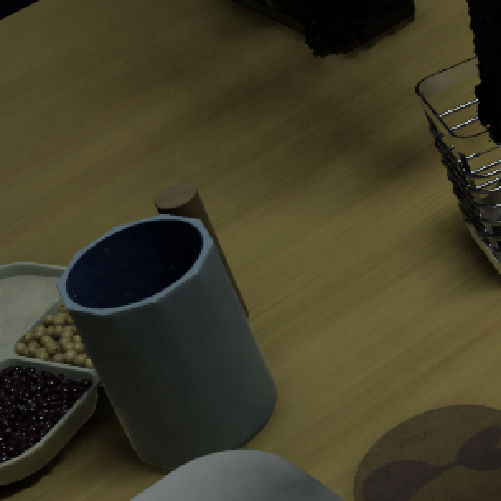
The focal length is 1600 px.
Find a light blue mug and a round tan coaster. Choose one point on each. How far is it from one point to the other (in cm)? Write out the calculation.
Light blue mug: pixel (170, 341), depth ≈ 78.5 cm
Round tan coaster: pixel (462, 447), depth ≈ 78.4 cm
Gap in the image plane ≈ 15.2 cm
Depth gap = 78.5 - 78.4 = 0.1 cm
Distance = sqrt(gap in the image plane^2 + depth gap^2) = sqrt(15.2^2 + 0.1^2) = 15.2 cm
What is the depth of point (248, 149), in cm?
109.0
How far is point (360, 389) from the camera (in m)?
0.849
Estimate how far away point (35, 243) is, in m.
1.059
